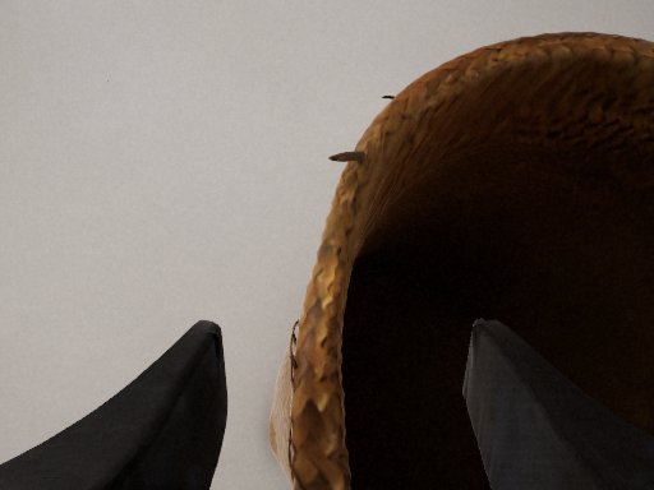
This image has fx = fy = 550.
> What's the camera depth reading for point x=607, y=363 (centimetres)? No need to be exact. Say it as you would aloud.
thirty-four centimetres
> From point x=459, y=144, how far is point x=611, y=178 (centimetres)? No need to be exact. Say it as you would aloud.
eight centimetres
> what depth is point x=492, y=398 at
Use centimetres. No need to be exact. Say it as you would aloud.
ten centimetres
> What's the z-distance of point x=530, y=14 from the camera (centimetres)? No need to be exact. Say it as you would aloud.
fifty-one centimetres
> I need to know: is point x=459, y=144 nearer the camera than point x=63, y=241 is? Reply YES or NO.
YES
> Guess how far point x=611, y=178 is from the lens. Use centimetres. No need to be exact. Say it as you would aloud.
twenty-six centimetres
